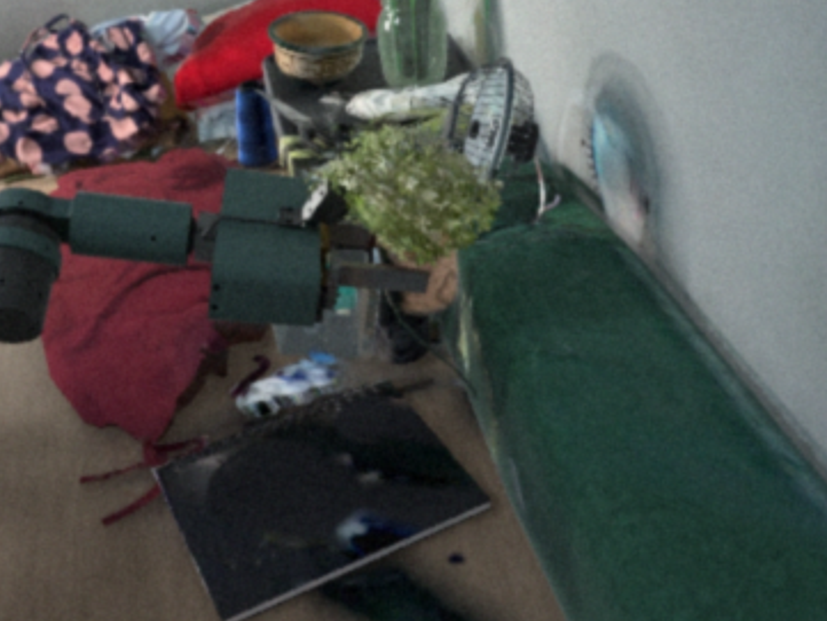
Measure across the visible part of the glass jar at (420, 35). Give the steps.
Real size ≈ 8.1 cm
Edge pixels: (378, 35), (446, 35)
Apparent size = 446 - 378 = 68 px
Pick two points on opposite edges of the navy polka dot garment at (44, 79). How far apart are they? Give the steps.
Real size ≈ 22.3 cm
Edge pixels: (43, 174), (46, 23)
Apparent size = √((46 - 43)² + (174 - 23)²) = 151 px
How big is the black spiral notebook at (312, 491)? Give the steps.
Real size ≈ 23.4 cm
Edge pixels: (188, 548), (437, 435)
Apparent size = √((437 - 188)² + (548 - 435)²) = 273 px
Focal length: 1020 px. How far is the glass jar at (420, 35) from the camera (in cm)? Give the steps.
Depth = focal length × real size / apparent size = 1020 × 8.1 / 68 = 121.5 cm
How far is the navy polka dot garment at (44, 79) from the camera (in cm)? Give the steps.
Depth = focal length × real size / apparent size = 1020 × 22.3 / 151 = 150.6 cm
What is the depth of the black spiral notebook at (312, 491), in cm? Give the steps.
Depth = focal length × real size / apparent size = 1020 × 23.4 / 273 = 87.4 cm
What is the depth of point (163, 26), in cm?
144.9
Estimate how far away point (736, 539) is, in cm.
58.8
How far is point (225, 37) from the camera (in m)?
1.47
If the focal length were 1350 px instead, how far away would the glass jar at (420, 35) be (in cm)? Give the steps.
Depth = focal length × real size / apparent size = 1350 × 8.1 / 68 = 160.8 cm
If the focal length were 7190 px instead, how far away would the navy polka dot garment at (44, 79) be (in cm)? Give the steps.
Depth = focal length × real size / apparent size = 7190 × 22.3 / 151 = 1061.8 cm
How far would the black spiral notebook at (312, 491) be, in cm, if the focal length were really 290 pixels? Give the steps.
Depth = focal length × real size / apparent size = 290 × 23.4 / 273 = 24.9 cm
